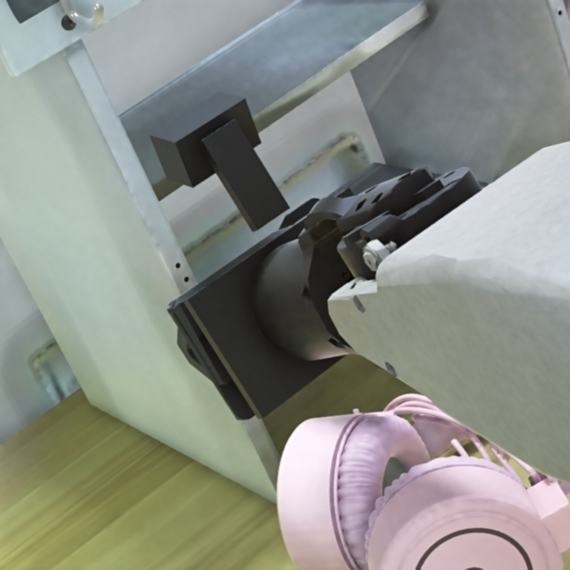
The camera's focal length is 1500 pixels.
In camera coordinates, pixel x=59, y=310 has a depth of 101 cm.
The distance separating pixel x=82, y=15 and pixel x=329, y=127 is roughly 51 cm.
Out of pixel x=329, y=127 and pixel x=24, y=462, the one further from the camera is pixel x=329, y=127.
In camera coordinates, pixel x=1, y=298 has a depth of 108 cm.
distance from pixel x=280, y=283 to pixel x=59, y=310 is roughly 38 cm
